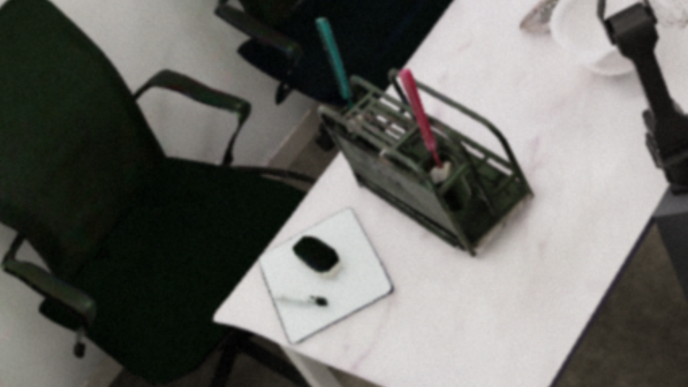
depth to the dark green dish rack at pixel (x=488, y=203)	2.70 m
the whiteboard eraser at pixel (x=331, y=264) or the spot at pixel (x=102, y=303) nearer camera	the whiteboard eraser at pixel (x=331, y=264)
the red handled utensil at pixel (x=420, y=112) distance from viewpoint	2.60 m
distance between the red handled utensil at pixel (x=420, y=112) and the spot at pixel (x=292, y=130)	1.56 m
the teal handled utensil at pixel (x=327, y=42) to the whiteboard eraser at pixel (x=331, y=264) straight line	0.43 m
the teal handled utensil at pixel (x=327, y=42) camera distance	2.78 m
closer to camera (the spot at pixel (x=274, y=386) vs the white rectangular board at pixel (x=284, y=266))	the white rectangular board at pixel (x=284, y=266)
